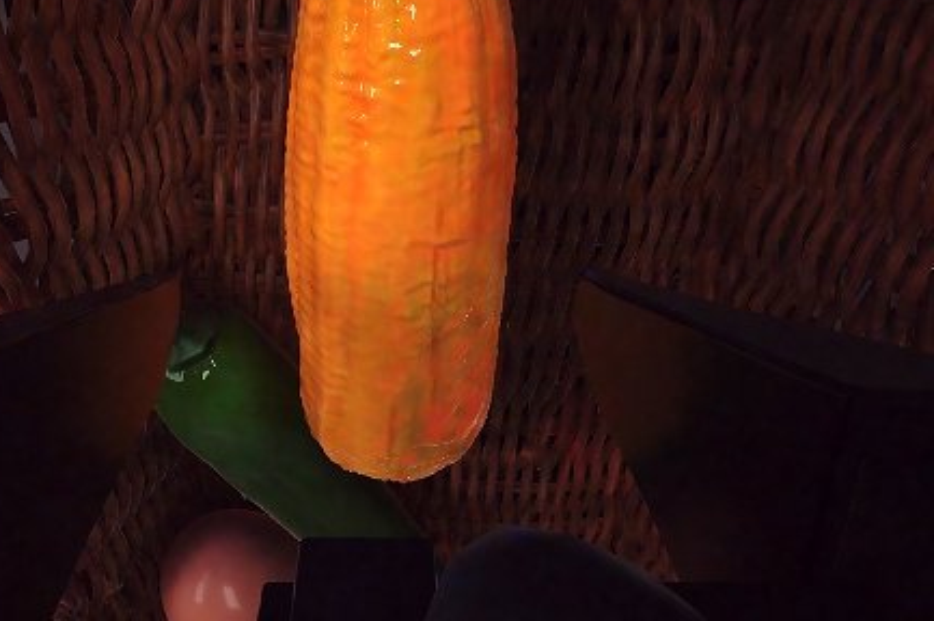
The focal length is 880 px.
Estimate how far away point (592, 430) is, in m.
0.25
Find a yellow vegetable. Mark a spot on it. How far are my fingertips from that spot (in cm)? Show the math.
Where the fingertips would meet: at (370, 285), depth ≈ 14.9 cm
Yellow vegetable: at (445, 70), depth ≈ 14.8 cm
Ahead = object depth − fingertip depth = 14.8 − 14.9 = -0.1 cm
Right of the fingertips ≈ 1.3 cm
Down from the fingertips ≈ -3.6 cm
Total distance = √(ahead² + right² + down²) = √((-0.1)² + 1.3² + (-3.6)²) = 3.8 cm
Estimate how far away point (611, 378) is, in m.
0.13
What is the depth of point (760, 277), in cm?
20.5
